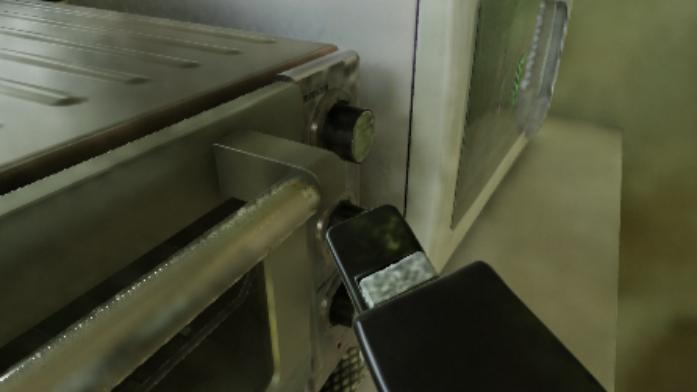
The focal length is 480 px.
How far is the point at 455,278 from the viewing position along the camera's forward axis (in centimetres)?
8.2

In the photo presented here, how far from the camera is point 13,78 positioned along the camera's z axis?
0.20 m

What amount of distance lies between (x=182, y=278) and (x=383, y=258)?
48mm

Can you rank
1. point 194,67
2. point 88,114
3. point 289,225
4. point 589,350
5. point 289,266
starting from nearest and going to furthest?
point 289,225 < point 88,114 < point 194,67 < point 289,266 < point 589,350

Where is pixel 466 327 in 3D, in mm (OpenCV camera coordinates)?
(19, 21, 73)

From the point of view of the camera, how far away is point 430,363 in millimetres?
69

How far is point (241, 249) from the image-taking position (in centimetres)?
13.2

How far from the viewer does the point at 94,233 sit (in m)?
0.14

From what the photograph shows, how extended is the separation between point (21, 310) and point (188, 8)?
35.7 centimetres

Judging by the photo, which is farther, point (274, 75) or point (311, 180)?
point (274, 75)

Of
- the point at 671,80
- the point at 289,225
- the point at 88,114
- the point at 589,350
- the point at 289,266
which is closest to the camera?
the point at 289,225

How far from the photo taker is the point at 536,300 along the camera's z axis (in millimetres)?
453

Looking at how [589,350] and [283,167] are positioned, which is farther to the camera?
[589,350]

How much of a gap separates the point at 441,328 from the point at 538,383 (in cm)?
1.7

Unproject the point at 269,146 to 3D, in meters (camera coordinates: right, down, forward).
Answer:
(-0.027, -0.017, 0.175)

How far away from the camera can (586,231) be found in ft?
1.83

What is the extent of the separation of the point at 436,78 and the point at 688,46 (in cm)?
68.2

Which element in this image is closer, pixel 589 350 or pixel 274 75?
pixel 274 75

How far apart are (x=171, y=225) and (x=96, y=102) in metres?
0.05

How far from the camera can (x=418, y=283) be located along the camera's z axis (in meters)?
0.10

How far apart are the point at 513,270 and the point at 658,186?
58.0cm

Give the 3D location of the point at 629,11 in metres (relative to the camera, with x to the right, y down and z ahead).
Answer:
(0.479, -0.315, 0.780)

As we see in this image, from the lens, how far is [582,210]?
1.974ft
